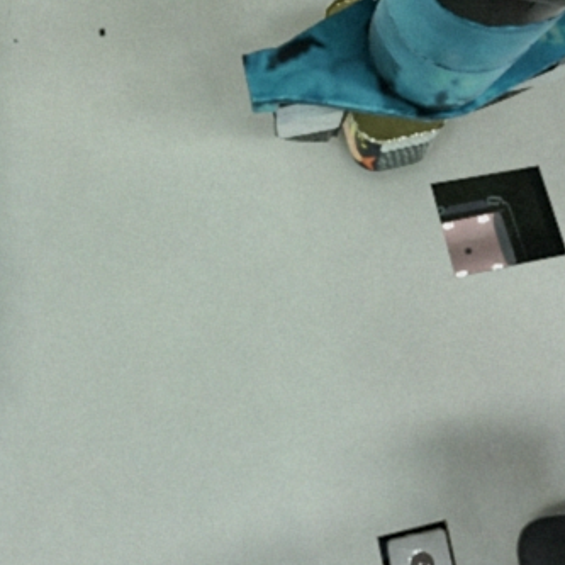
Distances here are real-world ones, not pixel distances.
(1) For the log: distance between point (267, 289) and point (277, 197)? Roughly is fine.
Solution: Approximately 6 centimeters.
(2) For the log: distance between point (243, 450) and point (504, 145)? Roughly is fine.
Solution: Approximately 24 centimeters.
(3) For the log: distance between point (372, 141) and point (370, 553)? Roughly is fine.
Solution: Approximately 22 centimeters.
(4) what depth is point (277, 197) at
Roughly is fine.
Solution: Point (277, 197) sits about 40 centimeters away.
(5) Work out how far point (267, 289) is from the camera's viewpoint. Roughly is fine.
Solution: Around 39 centimeters.
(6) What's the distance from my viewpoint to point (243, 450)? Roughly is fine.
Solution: Looks like 37 centimeters.
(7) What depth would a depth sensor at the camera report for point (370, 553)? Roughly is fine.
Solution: That's 36 centimeters.
